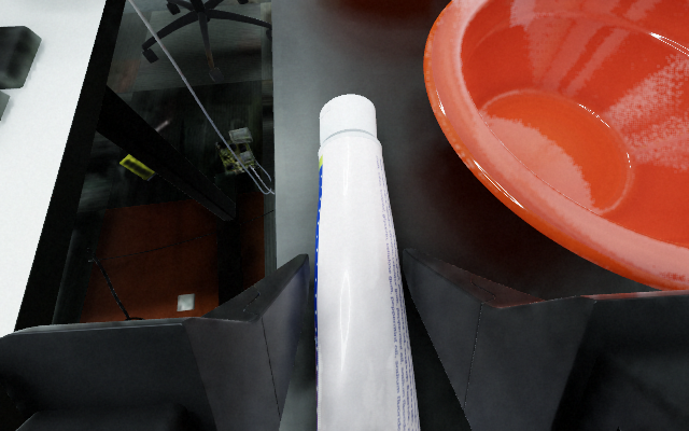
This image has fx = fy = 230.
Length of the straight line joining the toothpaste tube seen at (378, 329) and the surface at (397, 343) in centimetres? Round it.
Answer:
1 cm
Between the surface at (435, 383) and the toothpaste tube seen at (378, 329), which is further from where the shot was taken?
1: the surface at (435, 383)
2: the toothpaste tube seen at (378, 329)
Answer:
1
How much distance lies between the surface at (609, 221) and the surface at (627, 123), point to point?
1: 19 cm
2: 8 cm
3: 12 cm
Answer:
3
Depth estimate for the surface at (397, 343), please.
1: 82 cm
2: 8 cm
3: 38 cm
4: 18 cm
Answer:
2
